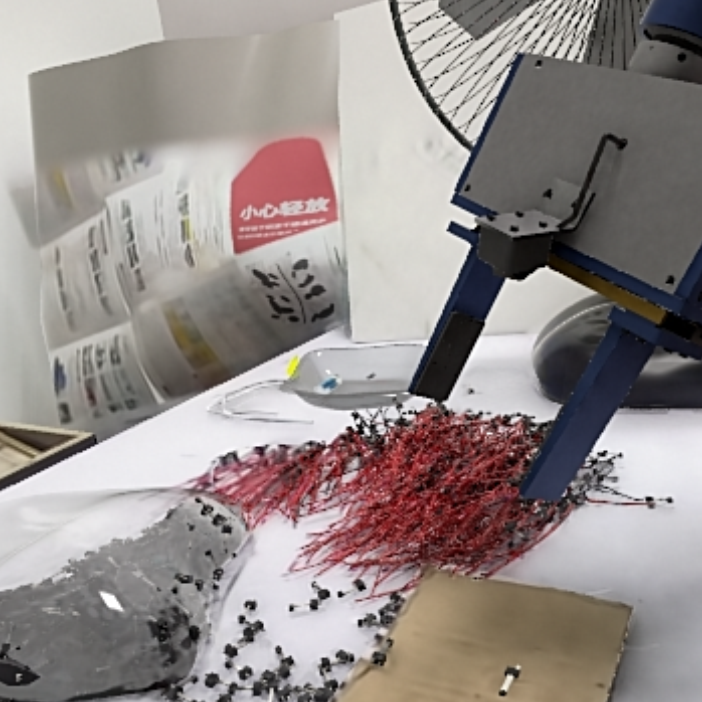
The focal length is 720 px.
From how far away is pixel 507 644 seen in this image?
1.126 feet

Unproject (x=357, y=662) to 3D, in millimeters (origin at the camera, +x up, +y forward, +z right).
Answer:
(-151, 348, 3)

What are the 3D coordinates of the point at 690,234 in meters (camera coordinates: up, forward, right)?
(0.044, 0.272, 0.129)

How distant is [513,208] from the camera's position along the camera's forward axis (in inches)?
13.73

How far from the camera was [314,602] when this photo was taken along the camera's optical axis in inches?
15.75

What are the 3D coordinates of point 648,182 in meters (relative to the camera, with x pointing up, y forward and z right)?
(0.068, 0.291, 0.121)

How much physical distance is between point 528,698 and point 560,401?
0.37 m

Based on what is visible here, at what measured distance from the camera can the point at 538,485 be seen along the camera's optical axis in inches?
12.70

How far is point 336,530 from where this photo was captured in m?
0.48

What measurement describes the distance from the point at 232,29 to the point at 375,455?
127.9 cm

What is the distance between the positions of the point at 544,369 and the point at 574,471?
35.6 cm

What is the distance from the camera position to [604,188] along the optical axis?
1.011 ft

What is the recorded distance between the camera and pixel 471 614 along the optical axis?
0.37 m

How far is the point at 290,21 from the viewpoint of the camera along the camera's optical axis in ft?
4.87

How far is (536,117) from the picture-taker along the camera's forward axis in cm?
34.9
